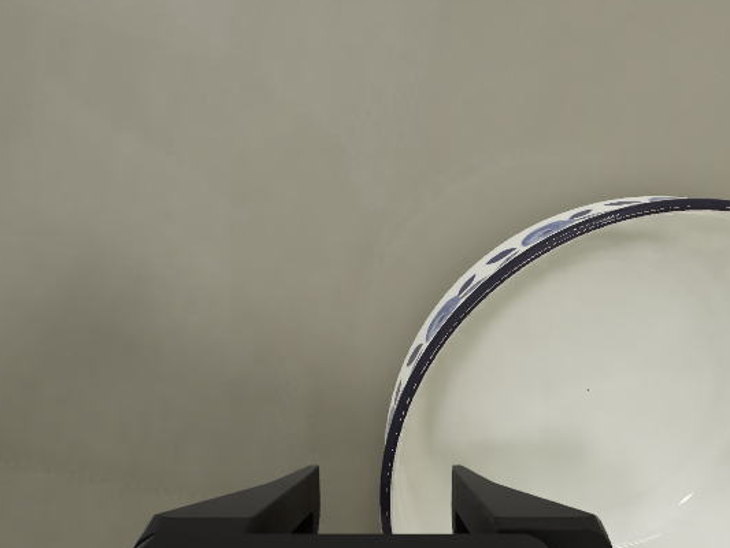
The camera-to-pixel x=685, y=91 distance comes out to 24.6 cm.
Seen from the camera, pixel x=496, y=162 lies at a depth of 24.8 cm.
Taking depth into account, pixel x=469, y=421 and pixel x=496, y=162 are 8.7 cm apart.
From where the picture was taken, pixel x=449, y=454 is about 26.2 cm away.
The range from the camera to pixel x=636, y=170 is 25.2 cm.
